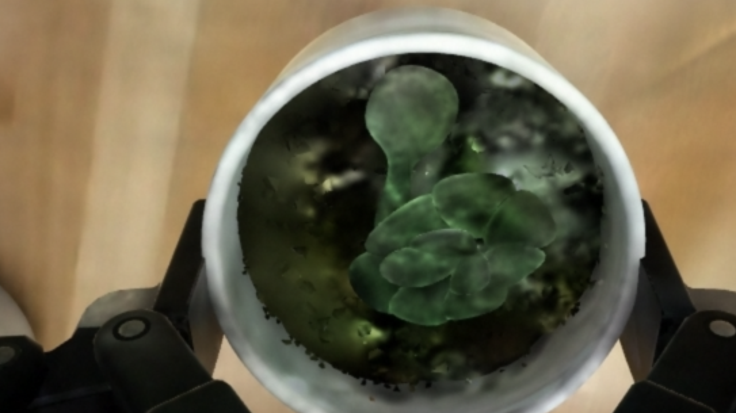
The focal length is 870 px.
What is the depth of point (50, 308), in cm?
29.5
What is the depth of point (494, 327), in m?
0.180
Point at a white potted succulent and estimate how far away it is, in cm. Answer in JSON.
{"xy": [384, 220], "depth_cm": 16.2}
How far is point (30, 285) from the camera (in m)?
0.293
